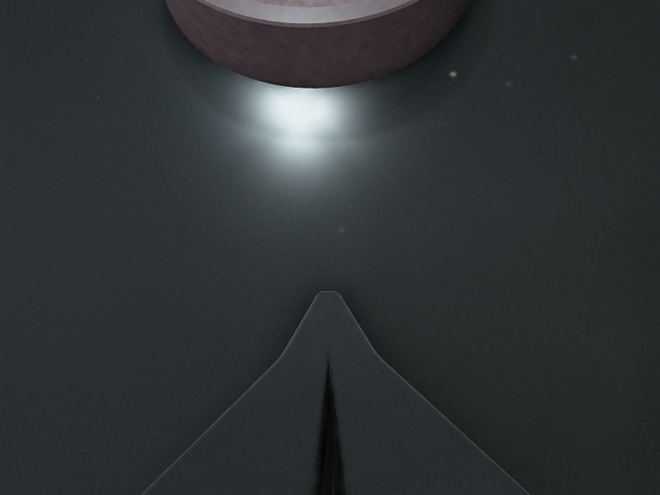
Distance (the spot at pixel (604, 2), the spot at pixel (336, 401)) (inches) = 5.7
distance from the spot at pixel (461, 93) to the spot at pixel (45, 130) (inches) = 4.4
nearest pick (the spot at pixel (45, 130), the spot at pixel (459, 369)) = spot at pixel (459, 369)
z offset the spot at pixel (604, 2) from the spot at pixel (336, 401) (inches) = 3.3
the spot at pixel (481, 291) camera distance (inches) = 4.9
depth of the spot at pixel (551, 16) (inches) = 5.9
